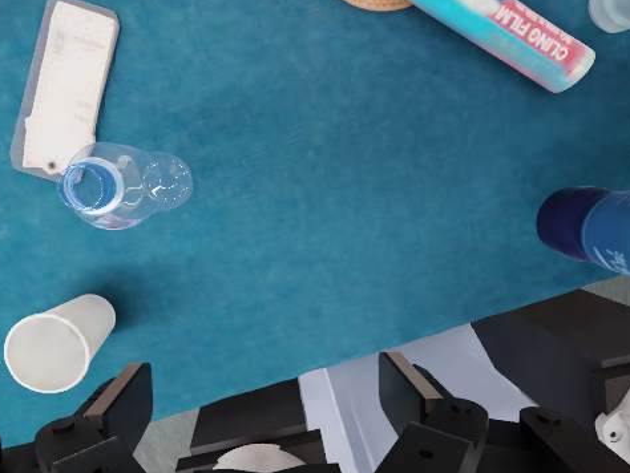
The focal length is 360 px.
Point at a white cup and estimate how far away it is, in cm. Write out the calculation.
Location: (87, 322)
Opposite edges: (49, 309), (77, 382)
Size in pixels = sqrt((77 - 49)^2 + (382 - 309)^2) = 78 px
Actual size ≈ 6.9 cm
Depth = focal length * actual size / size in pixels = 360 * 6.9 / 78 = 31.8 cm
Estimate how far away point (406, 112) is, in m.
0.380
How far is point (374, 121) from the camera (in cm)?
38.0
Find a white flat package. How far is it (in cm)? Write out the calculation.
Location: (55, 85)
Opposite edges: (44, 177), (87, 2)
Size in pixels = sqrt((87 - 44)^2 + (177 - 2)^2) = 180 px
Actual size ≈ 17.4 cm
Depth = focal length * actual size / size in pixels = 360 * 17.4 / 180 = 34.8 cm
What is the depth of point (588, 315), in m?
0.535
